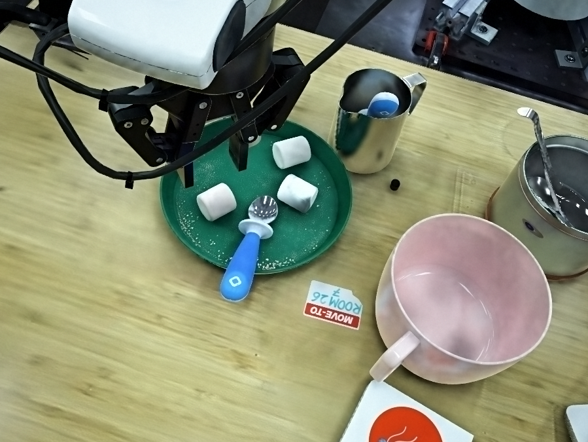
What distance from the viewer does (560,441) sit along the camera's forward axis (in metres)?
0.440

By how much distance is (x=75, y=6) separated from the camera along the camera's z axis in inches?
8.78

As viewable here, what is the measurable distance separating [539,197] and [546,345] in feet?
0.455

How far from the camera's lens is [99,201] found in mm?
514

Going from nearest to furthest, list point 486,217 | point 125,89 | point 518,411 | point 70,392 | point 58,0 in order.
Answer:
point 125,89
point 70,392
point 518,411
point 486,217
point 58,0

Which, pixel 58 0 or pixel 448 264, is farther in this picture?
pixel 58 0

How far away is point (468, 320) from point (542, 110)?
317 mm

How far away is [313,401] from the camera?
0.436 m

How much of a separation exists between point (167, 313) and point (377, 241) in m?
0.209

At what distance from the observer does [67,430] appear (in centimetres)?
40.6

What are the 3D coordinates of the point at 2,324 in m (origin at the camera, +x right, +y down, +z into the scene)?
(-0.239, 0.085, 0.443)

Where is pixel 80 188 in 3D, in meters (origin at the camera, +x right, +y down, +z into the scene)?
(-0.206, -0.031, 0.519)

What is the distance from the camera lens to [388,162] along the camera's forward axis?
56.9cm

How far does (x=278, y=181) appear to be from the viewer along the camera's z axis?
543 millimetres

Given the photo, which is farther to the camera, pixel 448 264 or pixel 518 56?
pixel 518 56

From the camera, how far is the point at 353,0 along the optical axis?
0.795 metres

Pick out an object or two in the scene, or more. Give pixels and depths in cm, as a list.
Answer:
- white marshmallow (295, 186): 50.8 cm
- large pink container (497, 304): 47.7 cm
- spoon (231, 288): 43.1 cm
- silver utensil (571, 209): 52.8 cm

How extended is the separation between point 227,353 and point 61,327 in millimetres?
139
